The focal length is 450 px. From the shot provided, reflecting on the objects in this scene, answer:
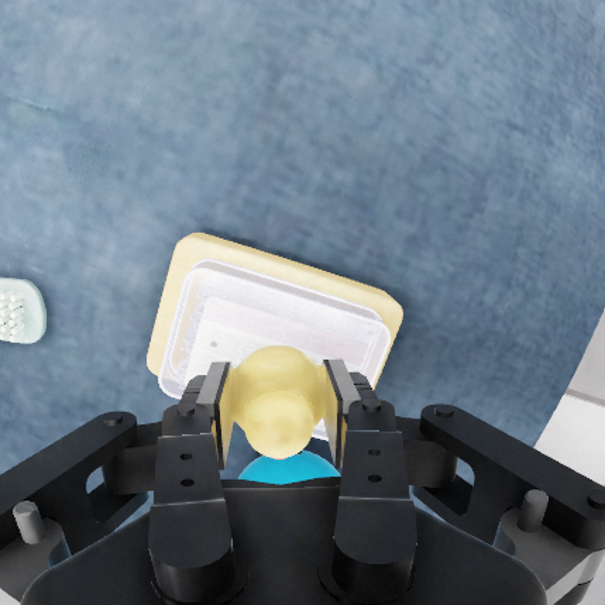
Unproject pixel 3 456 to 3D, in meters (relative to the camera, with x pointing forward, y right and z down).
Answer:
(0.245, -0.198, 0.104)

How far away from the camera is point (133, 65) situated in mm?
200

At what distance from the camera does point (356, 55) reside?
207mm

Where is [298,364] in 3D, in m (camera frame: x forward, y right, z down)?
(0.142, -0.001, 0.019)

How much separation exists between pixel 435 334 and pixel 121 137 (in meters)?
0.197

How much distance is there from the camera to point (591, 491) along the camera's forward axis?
7.0cm

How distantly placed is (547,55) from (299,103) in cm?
15.2

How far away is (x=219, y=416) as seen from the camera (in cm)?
12.1

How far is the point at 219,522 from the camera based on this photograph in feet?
0.200

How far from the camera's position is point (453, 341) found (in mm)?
246

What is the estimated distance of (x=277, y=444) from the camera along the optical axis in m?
0.131

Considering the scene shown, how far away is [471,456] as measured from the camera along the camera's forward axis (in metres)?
0.094

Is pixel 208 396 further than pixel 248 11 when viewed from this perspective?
No

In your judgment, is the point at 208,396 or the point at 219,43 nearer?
the point at 208,396

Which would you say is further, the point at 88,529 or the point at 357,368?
the point at 357,368

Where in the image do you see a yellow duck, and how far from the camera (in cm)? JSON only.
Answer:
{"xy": [284, 391], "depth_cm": 14.1}

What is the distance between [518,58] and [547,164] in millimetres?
62
